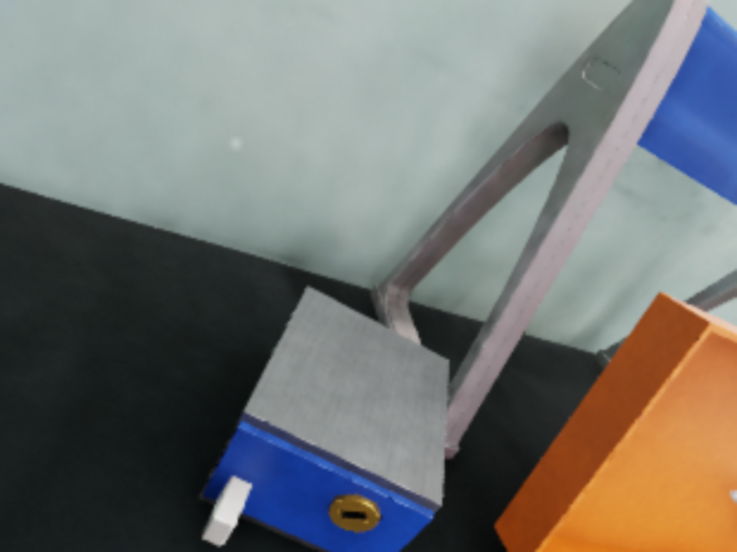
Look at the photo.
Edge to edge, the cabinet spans 3.6 inches.
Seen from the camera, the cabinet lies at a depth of 8.7 inches.
